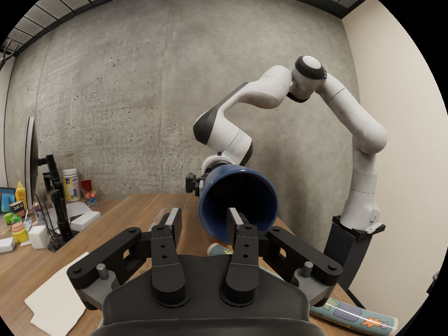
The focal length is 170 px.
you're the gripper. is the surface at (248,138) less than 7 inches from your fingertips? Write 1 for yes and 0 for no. 0
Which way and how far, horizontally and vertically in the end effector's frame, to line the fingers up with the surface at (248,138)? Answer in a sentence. The gripper should go 4.9 inches right and 3.3 inches up.
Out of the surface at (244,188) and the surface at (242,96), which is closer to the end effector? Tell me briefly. the surface at (244,188)
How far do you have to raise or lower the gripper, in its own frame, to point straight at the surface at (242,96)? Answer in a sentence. It's 8.5 inches up.
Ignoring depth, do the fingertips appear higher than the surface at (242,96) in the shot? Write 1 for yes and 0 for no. 0.
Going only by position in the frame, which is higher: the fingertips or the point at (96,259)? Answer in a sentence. The fingertips are higher in the frame.
